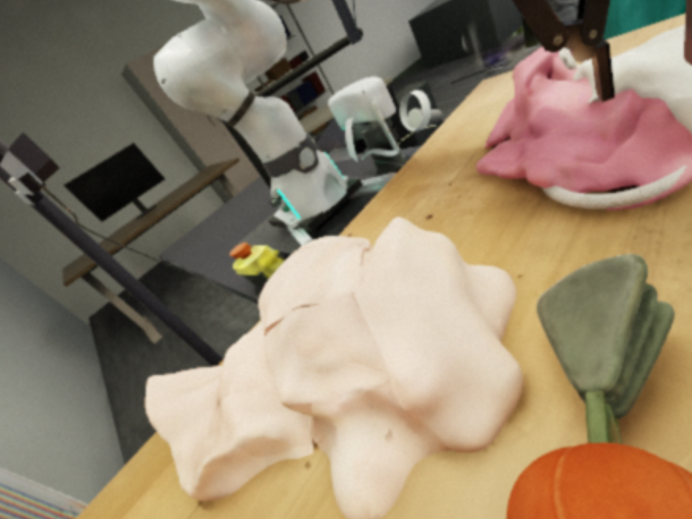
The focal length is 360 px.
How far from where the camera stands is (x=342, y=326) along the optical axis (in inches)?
9.86

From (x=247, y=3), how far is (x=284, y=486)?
0.71m

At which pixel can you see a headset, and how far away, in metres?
[350, 108], 0.791 metres

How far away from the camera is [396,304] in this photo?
9.56 inches

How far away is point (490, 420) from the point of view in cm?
21.7

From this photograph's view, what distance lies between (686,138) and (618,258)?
20.0cm

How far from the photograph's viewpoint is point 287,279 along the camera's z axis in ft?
0.95

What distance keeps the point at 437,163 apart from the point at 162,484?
21.51 inches

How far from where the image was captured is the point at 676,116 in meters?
0.30

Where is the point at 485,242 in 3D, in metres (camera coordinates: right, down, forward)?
(0.147, -0.017, 0.370)

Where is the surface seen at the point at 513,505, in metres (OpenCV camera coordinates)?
(0.069, 0.101, 0.142)

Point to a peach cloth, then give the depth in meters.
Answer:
(346, 371), 0.247 meters

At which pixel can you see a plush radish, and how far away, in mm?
[593, 518], 112 mm

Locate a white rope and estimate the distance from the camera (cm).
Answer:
(575, 201), 33.3 cm

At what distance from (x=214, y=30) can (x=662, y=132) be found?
65.6 centimetres

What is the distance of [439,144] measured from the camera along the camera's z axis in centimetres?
64.7

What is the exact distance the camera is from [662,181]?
0.957ft

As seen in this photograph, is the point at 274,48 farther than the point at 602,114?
Yes

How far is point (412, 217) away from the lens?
0.49 m

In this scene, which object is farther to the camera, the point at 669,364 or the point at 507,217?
the point at 507,217

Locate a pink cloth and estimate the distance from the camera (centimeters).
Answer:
[640,135], 31.8 centimeters

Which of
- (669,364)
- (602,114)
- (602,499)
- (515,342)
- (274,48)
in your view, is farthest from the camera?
(274,48)
